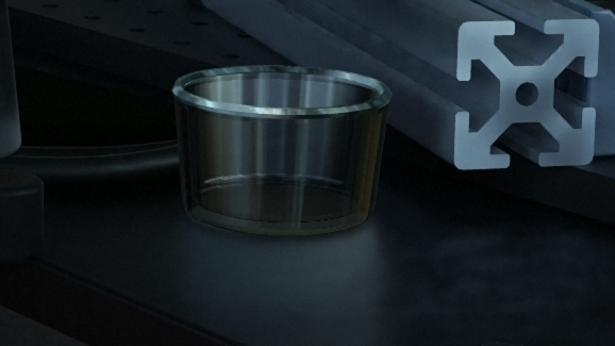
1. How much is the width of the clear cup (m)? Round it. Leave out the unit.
0.05
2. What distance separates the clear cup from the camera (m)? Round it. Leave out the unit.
0.69
